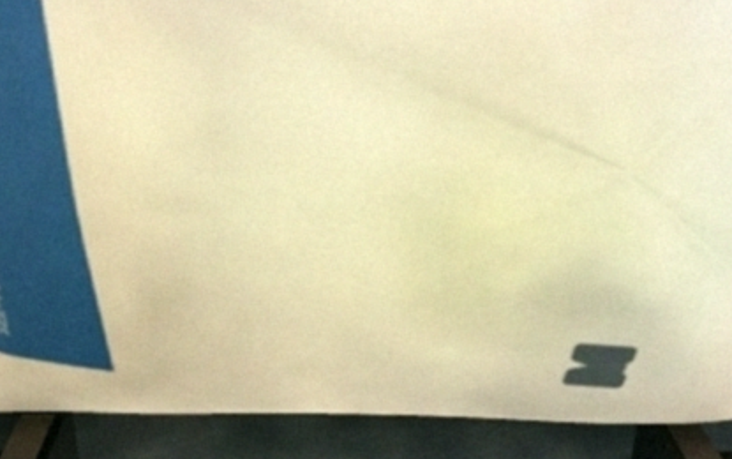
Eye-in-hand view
Q: Who's closer to the camera, the spot at pixel x=277, y=435 or the spot at pixel x=295, y=369?
A: spot at pixel x=295, y=369
Q: Who's closer to the camera, the spot at pixel x=487, y=412 or the spot at pixel x=575, y=159?
A: spot at pixel x=575, y=159
Q: Less than 5 cm from the camera: is that where the spot at pixel x=283, y=50 is?
A: no
Q: How far is the spot at pixel x=575, y=159 located from the spot at pixel x=295, y=369 in centimetres? Number only.
A: 4.6
